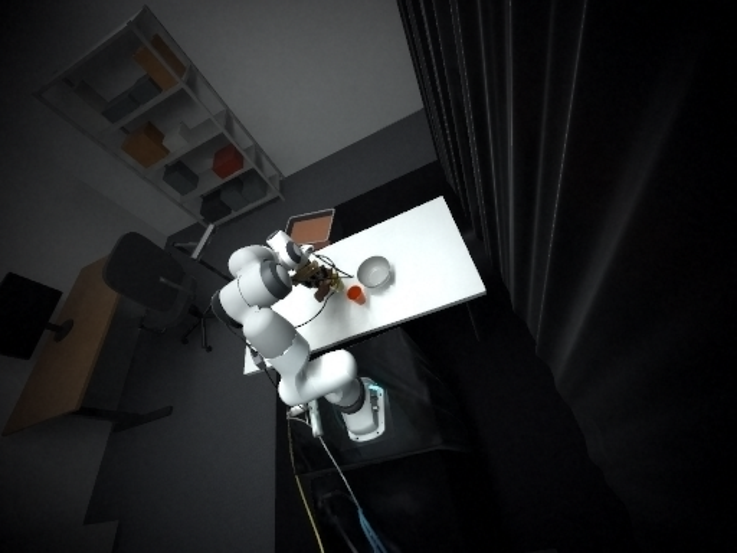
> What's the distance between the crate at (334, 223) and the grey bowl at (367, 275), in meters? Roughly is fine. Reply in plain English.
Straight-line distance, the crate at (334, 223) to the grey bowl at (367, 275): 1.3m.
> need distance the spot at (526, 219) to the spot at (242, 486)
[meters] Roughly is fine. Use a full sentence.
The straight-line distance between the spot at (526, 219) and the spot at (242, 486) is 2.3m.
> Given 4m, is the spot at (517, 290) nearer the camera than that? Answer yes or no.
yes
